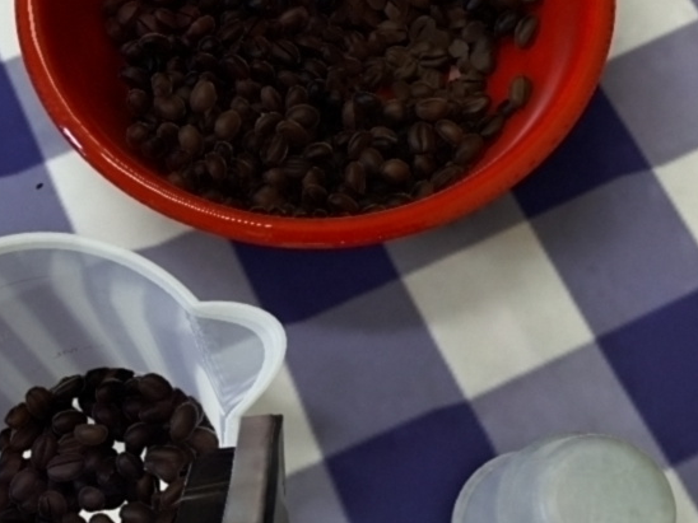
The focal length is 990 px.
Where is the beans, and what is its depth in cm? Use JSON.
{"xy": [92, 471], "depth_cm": 26.3}
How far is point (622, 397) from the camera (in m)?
0.282
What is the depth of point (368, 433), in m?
0.280
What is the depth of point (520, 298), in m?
0.293
